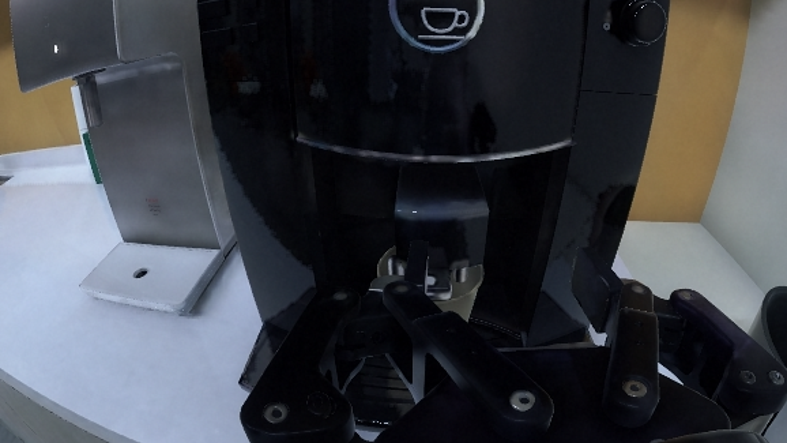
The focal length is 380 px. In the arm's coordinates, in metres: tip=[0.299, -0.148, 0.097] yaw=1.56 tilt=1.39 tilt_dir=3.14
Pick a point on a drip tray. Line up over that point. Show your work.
Drip tray: pixel (204, 281)
Where the gripper would land: (472, 407)
Gap right in the picture ~ -0.280 m
Gap up in the picture ~ 0.142 m
Picture right, in the arm's axes = (cos(yaw), sin(yaw)) = (cos(1.56), sin(1.56)) = (0.011, 1.000)
Picture up, in the arm's axes = (-sin(yaw), cos(yaw)) = (-1.000, 0.011)
Move = gap right * picture right + gap up * picture up = -0.280 * (0.011, 1.000) + 0.142 * (-1.000, 0.011) = (-0.145, -0.278) m
Goal = tip + move = (0.299, -0.148) + (-0.145, -0.278) = (0.154, -0.426) m
Distance to move = sqrt((-0.145)**2 + (-0.278)**2) = 0.314 m
Lined up already (within 0.02 m)? 0.314 >= 0.02, so no
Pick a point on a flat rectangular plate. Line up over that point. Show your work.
Flat rectangular plate: pixel (168, 282)
Where the gripper would land: (472, 407)
Gap right in the picture ~ -0.318 m
Gap up in the picture ~ 0.123 m
Picture right, in the arm's axes = (cos(yaw), sin(yaw)) = (cos(1.56), sin(1.56)) = (0.011, 1.000)
Picture up, in the arm's axes = (-sin(yaw), cos(yaw)) = (-1.000, 0.011)
Move = gap right * picture right + gap up * picture up = -0.318 * (0.011, 1.000) + 0.123 * (-1.000, 0.011) = (-0.126, -0.317) m
Goal = tip + move = (0.299, -0.148) + (-0.126, -0.317) = (0.173, -0.465) m
Distance to move = sqrt((-0.126)**2 + (-0.317)**2) = 0.341 m
Lined up already (within 0.02 m)? 0.341 >= 0.02, so no
